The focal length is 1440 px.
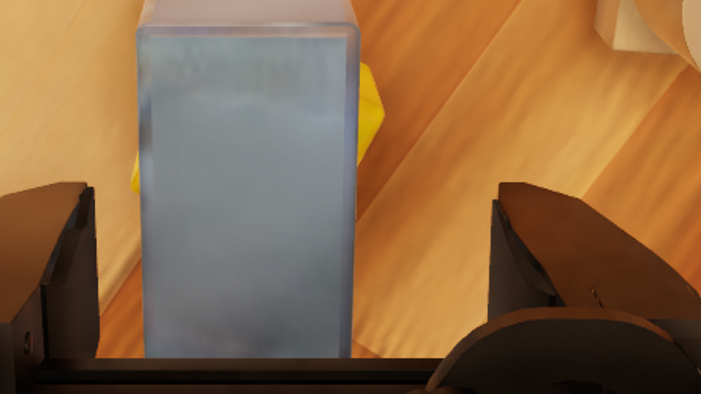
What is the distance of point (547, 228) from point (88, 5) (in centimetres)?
10.4

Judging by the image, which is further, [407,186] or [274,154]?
[407,186]

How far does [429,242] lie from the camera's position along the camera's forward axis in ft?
0.855

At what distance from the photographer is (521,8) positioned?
247 millimetres

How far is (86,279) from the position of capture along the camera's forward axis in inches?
6.80

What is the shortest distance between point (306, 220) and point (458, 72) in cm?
6.6

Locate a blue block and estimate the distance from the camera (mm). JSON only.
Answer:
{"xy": [290, 123], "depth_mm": 190}

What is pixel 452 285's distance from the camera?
0.264 meters

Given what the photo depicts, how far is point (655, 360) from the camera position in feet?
0.436

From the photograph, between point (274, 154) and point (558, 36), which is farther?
point (558, 36)

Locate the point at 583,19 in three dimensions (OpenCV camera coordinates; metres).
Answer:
(0.040, -0.030, 0.248)

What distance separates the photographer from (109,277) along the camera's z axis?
0.259 metres

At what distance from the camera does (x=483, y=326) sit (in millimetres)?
133

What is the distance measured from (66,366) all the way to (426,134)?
117 millimetres

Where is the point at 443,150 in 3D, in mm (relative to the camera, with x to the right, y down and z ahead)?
(16, -8, 255)

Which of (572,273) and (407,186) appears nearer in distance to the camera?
(572,273)

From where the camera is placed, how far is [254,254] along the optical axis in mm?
196
